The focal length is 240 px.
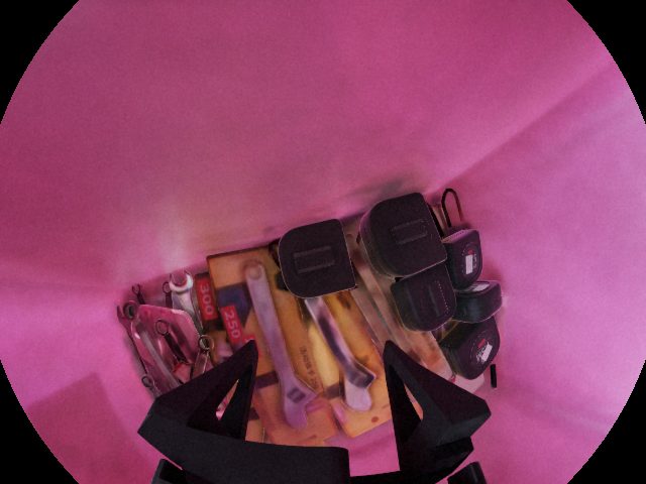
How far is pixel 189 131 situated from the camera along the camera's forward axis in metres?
0.061

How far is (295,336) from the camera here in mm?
236

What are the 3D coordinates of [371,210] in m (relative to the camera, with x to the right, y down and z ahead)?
(0.049, -0.032, 0.233)

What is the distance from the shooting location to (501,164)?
0.636 feet

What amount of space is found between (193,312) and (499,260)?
14.44 inches

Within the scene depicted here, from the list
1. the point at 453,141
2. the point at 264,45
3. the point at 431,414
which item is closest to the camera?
the point at 264,45

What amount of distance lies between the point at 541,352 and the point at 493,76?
1.020 feet

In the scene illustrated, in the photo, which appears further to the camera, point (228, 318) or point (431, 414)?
point (228, 318)

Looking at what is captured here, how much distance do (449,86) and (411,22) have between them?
0.044m

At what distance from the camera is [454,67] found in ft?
0.206

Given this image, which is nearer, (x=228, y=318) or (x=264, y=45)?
(x=264, y=45)

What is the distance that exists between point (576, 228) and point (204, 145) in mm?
288

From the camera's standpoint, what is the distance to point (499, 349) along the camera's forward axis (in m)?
0.248

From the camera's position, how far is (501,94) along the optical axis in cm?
8.4

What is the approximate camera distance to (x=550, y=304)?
171mm

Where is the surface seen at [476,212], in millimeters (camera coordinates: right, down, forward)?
(197, -38, 258)

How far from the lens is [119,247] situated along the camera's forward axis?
11.2cm
